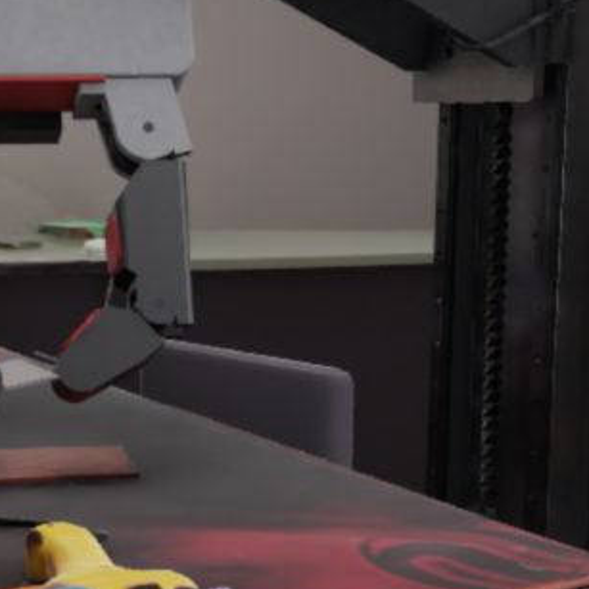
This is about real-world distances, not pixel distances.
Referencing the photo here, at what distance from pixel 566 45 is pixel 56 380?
2.169ft

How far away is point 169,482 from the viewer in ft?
2.737

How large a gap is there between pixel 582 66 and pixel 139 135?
1.997ft

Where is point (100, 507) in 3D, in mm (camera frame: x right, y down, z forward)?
(-99, 109, 780)

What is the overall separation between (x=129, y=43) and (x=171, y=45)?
0.074ft

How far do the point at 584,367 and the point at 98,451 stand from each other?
2.104 feet

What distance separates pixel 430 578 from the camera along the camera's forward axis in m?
0.669

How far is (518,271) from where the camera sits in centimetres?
139.9

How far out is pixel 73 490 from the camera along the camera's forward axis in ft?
2.675

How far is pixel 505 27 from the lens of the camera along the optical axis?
1270 mm

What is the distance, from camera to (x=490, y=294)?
1.382 m

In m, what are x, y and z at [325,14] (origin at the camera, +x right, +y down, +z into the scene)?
(0.024, -0.231, 1.303)

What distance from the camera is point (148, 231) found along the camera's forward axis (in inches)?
31.69

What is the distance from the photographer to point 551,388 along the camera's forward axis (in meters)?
1.342

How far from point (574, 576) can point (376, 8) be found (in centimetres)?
75.8

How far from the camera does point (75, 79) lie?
31.87 inches

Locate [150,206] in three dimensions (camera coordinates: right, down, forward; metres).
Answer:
(-0.075, -0.046, 0.808)
